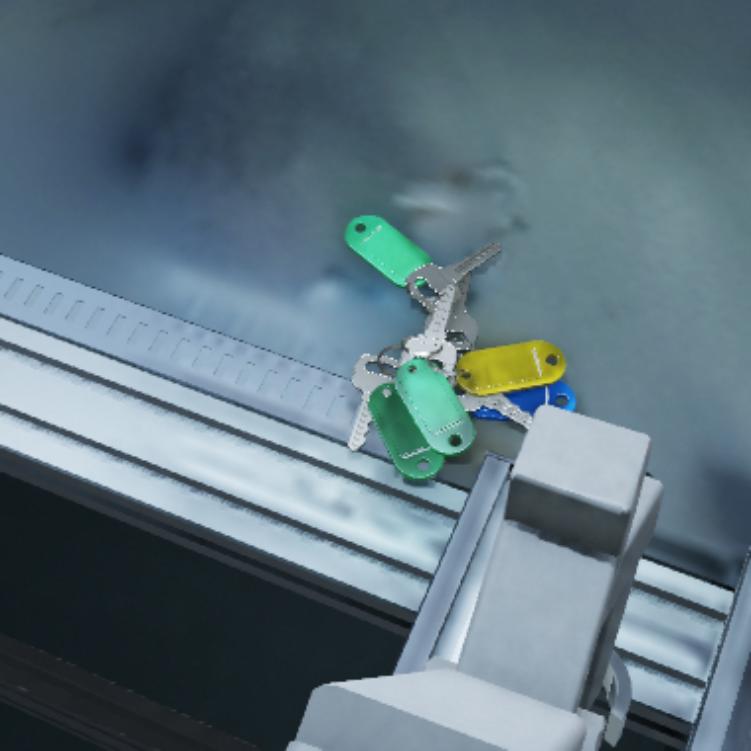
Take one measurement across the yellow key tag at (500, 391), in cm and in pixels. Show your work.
True span: about 3.2 cm
Opposite edges: (494, 347), (504, 416)
Apparent span = sqrt((504 - 494)^2 + (416 - 347)^2) = 70 px
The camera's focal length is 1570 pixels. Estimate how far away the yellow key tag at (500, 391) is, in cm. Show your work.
Depth = focal length * true span / apparent span = 1570 * 3.2 / 70 = 71.8 cm
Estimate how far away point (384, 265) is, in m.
0.736
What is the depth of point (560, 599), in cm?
42.2
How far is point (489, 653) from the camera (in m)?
0.421
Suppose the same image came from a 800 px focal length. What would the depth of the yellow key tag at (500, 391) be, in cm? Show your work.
Depth = focal length * true span / apparent span = 800 * 3.2 / 70 = 36.6 cm
